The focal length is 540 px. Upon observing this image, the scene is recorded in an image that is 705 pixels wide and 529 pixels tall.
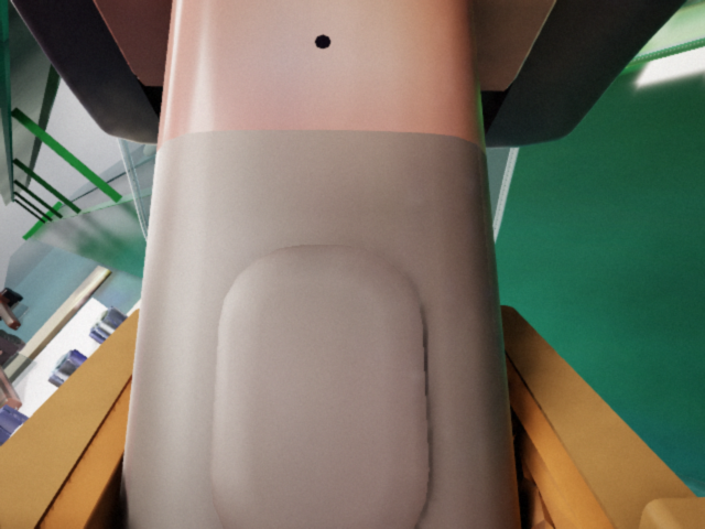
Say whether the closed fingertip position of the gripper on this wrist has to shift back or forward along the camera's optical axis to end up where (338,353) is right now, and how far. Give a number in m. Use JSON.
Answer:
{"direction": "back", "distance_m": 0.029}

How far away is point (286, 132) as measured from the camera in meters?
0.043

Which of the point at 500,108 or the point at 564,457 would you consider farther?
the point at 500,108

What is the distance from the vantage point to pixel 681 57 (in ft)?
1.327

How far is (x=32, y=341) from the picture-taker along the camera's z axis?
139.4cm

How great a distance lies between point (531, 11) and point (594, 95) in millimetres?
33

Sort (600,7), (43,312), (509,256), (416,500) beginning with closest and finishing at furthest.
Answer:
(416,500) < (600,7) < (509,256) < (43,312)

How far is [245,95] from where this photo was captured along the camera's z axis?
0.146 ft

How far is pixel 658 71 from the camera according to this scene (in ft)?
1.354

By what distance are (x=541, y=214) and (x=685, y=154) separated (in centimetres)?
9.5

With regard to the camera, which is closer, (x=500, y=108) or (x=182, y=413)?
(x=182, y=413)

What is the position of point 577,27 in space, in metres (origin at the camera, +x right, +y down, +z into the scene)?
(0.033, -0.035, 0.079)

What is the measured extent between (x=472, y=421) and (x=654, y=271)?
298 millimetres

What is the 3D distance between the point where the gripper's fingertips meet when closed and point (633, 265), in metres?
0.289

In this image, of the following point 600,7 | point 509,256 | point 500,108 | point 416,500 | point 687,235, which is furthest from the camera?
point 509,256

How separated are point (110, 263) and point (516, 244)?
1428 mm

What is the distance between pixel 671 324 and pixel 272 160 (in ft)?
0.914

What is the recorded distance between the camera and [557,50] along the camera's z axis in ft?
0.273

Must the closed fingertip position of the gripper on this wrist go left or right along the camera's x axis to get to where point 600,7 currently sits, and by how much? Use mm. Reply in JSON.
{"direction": "right", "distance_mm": 38}

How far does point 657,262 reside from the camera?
29.5 centimetres

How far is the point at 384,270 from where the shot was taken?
0.040m

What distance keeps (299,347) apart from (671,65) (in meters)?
0.469

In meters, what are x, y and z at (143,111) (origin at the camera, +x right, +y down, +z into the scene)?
(-0.038, -0.027, 0.097)

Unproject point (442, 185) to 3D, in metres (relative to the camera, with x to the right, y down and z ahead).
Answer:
(0.007, -0.006, 0.043)

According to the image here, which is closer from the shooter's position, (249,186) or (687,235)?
(249,186)

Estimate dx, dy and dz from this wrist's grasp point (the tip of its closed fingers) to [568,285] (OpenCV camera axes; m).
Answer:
(0.134, 0.001, 0.260)

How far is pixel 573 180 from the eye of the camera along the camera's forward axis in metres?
0.393
